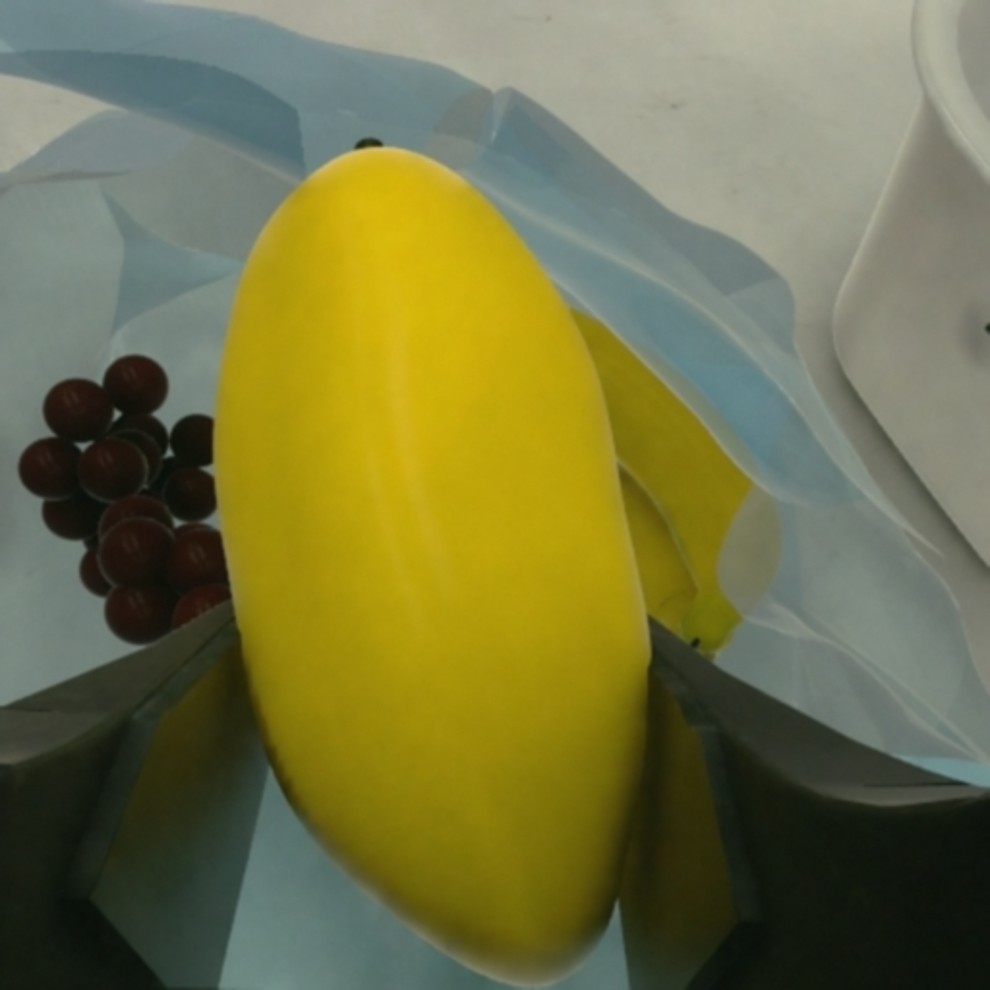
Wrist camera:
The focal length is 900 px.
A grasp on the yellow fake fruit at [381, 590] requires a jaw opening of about 0.05 m.
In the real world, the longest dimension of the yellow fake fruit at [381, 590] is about 0.11 m.
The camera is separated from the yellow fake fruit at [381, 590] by 0.10 m.
